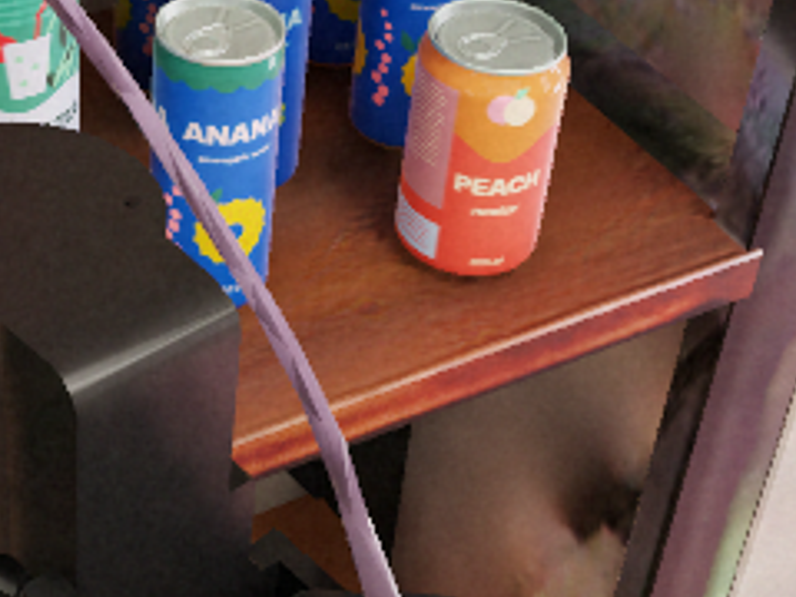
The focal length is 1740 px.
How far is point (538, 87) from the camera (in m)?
0.724
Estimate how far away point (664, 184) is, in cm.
85.9
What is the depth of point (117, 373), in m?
0.287
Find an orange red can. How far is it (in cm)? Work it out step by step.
Pixel: (475, 170)
Opposite edges: (452, 274), (505, 0)
Span in pixels = √((505 − 452)² + (274 − 0)²) = 279 px
Actual span ≈ 12.3 cm
Depth = focal length × actual span / span in pixels = 1740 × 12.3 / 279 = 76.7 cm
